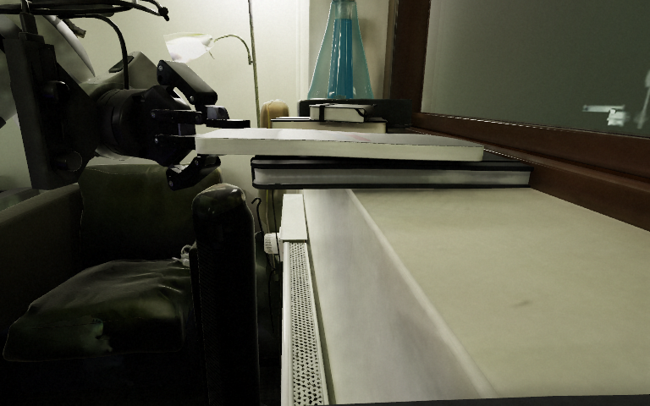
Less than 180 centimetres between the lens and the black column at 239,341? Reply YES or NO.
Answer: YES
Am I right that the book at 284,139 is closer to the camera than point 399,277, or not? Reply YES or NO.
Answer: NO
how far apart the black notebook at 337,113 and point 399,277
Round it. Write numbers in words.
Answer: Twenty-nine centimetres
